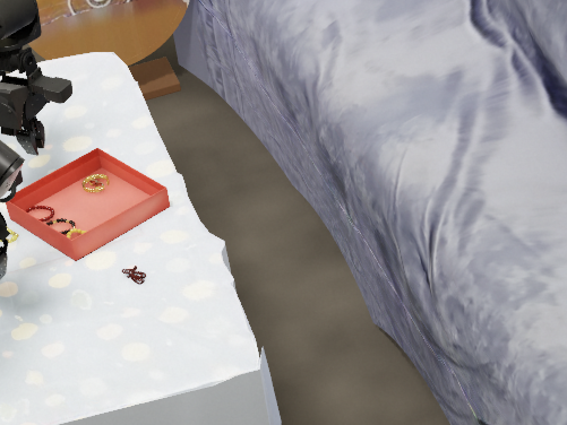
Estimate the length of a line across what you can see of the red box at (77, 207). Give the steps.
Physical size ≈ 25.4 cm
Endpoints: (33, 233), (140, 172)
Size in pixels = √((140 - 33)² + (233 - 172)²) = 123 px
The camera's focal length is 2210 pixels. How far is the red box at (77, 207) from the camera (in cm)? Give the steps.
Distance from the camera = focal length · physical size / size in pixels = 2210 · 25.4 / 123 = 456.4 cm
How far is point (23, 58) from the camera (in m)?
4.405
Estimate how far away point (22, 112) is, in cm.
442.5
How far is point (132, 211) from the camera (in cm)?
439.0
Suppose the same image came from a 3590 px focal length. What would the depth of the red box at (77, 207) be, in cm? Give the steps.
Distance from the camera = focal length · physical size / size in pixels = 3590 · 25.4 / 123 = 741.3 cm
